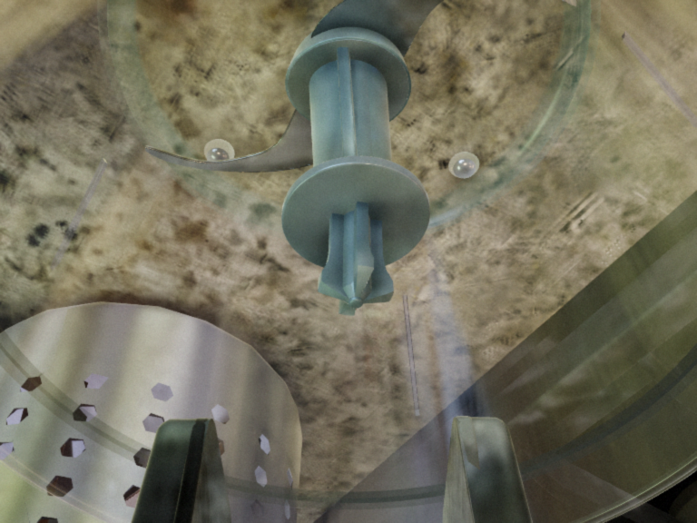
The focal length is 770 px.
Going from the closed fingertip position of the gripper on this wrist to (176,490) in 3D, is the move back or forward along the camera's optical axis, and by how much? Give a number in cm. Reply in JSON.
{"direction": "back", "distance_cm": 1.7}

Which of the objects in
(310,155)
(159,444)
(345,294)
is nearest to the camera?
(159,444)

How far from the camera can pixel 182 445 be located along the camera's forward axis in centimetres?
8.7

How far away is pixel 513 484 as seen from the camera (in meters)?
0.083

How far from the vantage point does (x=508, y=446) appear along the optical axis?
8.8 cm

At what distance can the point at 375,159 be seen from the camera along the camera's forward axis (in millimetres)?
133

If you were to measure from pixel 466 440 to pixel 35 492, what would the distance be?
0.140 metres

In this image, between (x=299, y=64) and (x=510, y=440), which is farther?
(x=299, y=64)

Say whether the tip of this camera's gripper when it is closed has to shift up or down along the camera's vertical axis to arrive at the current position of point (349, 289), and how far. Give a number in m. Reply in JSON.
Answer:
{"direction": "up", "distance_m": 0.022}

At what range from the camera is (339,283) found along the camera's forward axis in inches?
5.03

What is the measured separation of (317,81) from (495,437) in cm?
10.1

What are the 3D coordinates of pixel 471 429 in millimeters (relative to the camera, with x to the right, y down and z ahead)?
(14, 19, 90)

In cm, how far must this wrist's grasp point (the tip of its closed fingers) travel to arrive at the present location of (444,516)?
1.6

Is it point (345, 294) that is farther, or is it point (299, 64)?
point (299, 64)

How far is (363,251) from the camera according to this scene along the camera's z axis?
128mm

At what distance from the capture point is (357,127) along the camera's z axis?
15.0cm

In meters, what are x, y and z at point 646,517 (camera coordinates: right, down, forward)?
(0.111, 0.095, 0.287)

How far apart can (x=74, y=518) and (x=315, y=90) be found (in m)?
0.116

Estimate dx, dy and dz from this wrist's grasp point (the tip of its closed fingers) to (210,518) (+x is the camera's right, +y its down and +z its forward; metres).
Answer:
(-0.014, 0.003, -0.009)

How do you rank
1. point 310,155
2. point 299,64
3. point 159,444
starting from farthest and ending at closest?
1. point 310,155
2. point 299,64
3. point 159,444

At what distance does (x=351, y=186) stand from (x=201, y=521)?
0.223 ft

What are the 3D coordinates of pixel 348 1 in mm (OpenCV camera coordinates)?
(0, -56, 165)

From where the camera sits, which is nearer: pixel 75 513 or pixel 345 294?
pixel 345 294

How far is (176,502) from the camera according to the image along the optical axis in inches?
3.16

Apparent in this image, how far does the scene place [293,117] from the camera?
18.4 centimetres

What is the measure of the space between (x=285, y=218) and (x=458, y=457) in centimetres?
6.4

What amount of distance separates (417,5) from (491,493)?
0.380 ft
